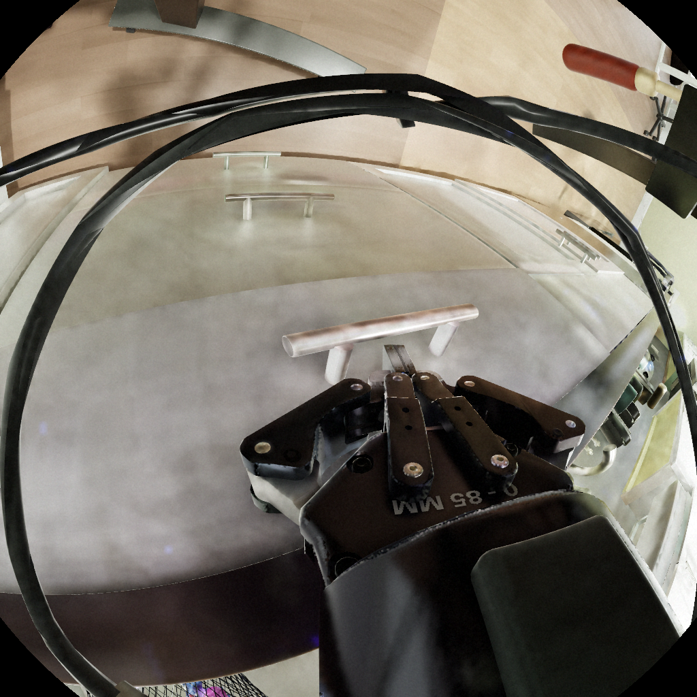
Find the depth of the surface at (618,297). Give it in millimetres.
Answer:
The depth is 487 millimetres.
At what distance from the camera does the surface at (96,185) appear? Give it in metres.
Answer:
0.374 metres or so.
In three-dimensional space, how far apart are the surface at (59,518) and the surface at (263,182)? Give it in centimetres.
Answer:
It's about 50.3 centimetres.
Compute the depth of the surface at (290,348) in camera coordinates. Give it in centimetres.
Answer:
Roughly 13.6 centimetres.
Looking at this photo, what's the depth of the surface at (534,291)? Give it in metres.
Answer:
About 0.322 metres.
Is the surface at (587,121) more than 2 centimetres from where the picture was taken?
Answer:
yes
